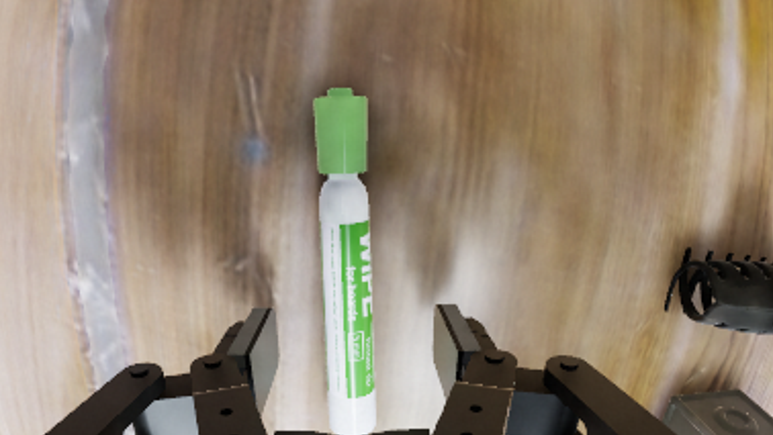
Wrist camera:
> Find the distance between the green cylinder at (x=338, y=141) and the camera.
5.4 in
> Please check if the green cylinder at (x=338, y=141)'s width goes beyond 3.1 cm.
no
